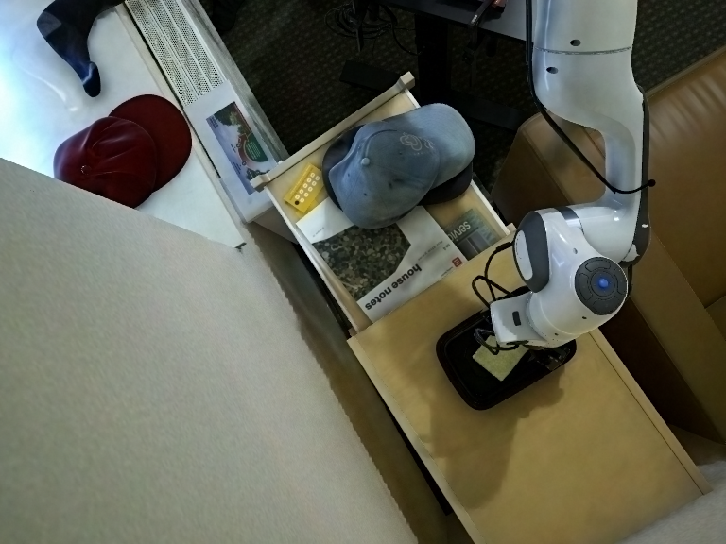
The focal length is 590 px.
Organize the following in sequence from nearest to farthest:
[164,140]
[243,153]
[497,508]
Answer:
[497,508] < [164,140] < [243,153]

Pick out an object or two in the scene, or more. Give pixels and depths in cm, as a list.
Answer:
- dark sock (66,15): 114.8 cm
- light blue cap (372,163): 103.0 cm
- dark cap (337,148): 115.3 cm
- open drawer (277,187): 118.5 cm

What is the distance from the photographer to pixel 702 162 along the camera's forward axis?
1.330 metres

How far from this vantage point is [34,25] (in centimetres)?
119.5

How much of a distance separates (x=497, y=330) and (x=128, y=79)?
0.862 meters

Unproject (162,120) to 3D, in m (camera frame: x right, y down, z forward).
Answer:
(-0.387, -0.292, 1.130)

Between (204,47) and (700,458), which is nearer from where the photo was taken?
(700,458)

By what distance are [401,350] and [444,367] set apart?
9.4 cm

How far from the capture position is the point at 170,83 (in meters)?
1.334

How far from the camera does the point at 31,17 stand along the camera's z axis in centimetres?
119.8

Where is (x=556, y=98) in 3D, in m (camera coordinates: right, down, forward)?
(0.225, -0.202, 0.685)

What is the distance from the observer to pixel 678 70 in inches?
70.42

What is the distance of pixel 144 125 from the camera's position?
3.710 feet

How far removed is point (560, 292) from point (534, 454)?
42.3 centimetres

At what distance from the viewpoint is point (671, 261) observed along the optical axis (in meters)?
1.081

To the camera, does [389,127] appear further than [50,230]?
Yes

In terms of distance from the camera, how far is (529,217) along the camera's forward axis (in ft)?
2.630

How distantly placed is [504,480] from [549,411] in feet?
0.481
